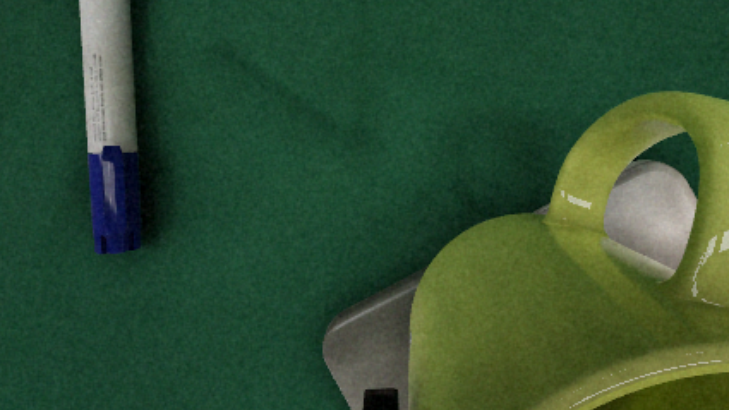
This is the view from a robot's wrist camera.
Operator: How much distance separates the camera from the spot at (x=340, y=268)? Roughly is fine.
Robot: Approximately 16 cm.
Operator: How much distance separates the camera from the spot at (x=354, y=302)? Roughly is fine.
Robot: Approximately 16 cm.
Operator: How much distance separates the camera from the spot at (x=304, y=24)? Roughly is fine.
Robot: Approximately 15 cm.
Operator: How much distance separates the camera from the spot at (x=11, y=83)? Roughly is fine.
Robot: Approximately 17 cm.
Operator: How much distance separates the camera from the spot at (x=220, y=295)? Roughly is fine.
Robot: Approximately 17 cm.
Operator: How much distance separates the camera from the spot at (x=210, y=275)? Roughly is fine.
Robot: Approximately 17 cm.
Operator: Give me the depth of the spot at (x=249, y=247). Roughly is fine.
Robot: Approximately 17 cm.
